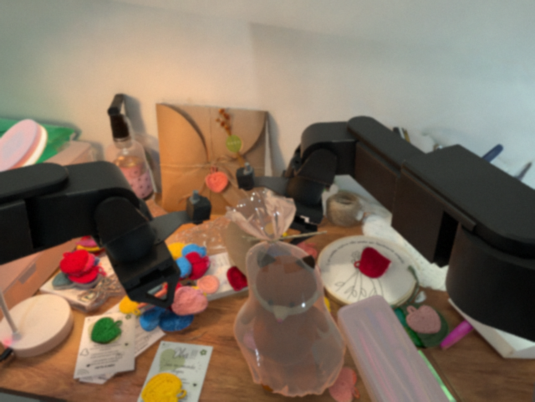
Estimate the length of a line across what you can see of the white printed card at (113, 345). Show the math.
Actual size ≈ 7.8 cm
Edge pixels: (80, 344), (134, 346)
Size in pixels = sqrt((134 - 80)^2 + (346 - 344)^2) = 54 px
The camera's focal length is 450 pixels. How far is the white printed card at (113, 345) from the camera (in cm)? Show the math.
Depth = focal length * actual size / size in pixels = 450 * 7.8 / 54 = 65.0 cm
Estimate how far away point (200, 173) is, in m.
0.84
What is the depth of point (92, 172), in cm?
47.2
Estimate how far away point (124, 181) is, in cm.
47.9
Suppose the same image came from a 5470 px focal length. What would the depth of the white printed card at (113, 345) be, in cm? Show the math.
Depth = focal length * actual size / size in pixels = 5470 * 7.8 / 54 = 790.1 cm
